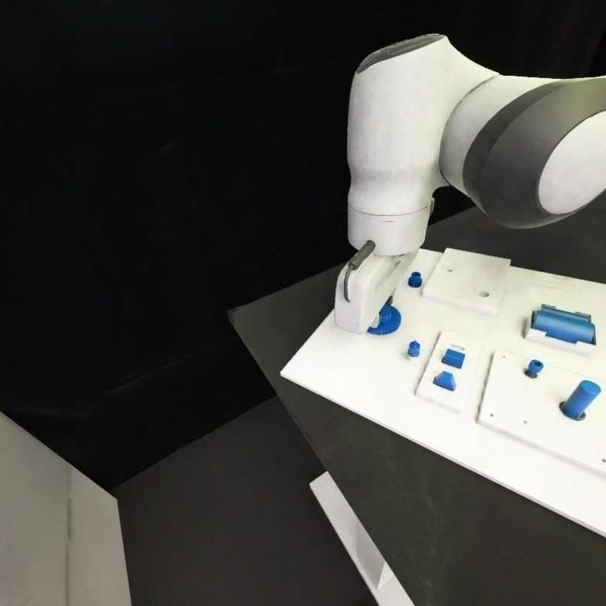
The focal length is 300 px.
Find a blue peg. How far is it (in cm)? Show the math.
Location: (581, 397)
Endpoints: (566, 415), (594, 382)
Apparent span = √((594 − 566)² + (415 − 382)²) = 43 px
Actual span ≈ 4.4 cm
Distance from the camera = focal length × actual span ÷ apparent span = 300 × 4.4 ÷ 43 = 30.7 cm
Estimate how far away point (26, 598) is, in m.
0.513
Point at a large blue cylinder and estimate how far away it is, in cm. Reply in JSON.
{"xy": [572, 332], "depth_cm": 36.9}
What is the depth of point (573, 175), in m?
0.198
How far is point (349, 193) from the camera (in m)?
0.327
